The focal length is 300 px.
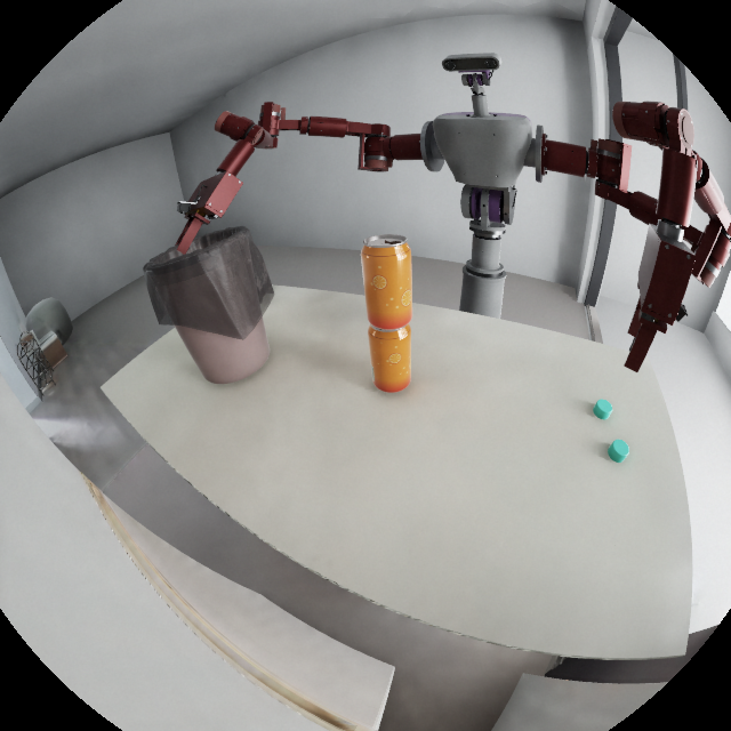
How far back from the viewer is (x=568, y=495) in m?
0.301

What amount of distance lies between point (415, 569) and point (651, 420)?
0.469 m

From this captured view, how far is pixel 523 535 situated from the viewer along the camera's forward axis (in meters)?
0.276

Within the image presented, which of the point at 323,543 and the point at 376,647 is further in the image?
the point at 376,647

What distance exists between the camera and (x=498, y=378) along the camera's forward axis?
485 mm

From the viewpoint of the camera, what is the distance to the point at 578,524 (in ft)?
0.874

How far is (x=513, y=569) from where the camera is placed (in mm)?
247

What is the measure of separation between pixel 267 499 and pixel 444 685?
0.908m

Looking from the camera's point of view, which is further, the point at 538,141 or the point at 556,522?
the point at 538,141

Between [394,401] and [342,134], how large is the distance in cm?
89.1

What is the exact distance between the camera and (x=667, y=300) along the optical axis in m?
0.196

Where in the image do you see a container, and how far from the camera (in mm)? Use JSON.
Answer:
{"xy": [194, 291], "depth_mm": 389}

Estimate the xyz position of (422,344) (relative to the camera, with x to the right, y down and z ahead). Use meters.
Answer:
(0.110, -0.041, 0.582)

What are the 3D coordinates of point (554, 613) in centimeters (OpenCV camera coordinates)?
(19.6, 25.8, 19.4)

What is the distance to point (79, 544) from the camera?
130 mm

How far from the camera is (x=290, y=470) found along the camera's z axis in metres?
0.384

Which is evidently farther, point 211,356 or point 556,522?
point 211,356

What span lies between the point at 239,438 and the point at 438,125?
89.8cm
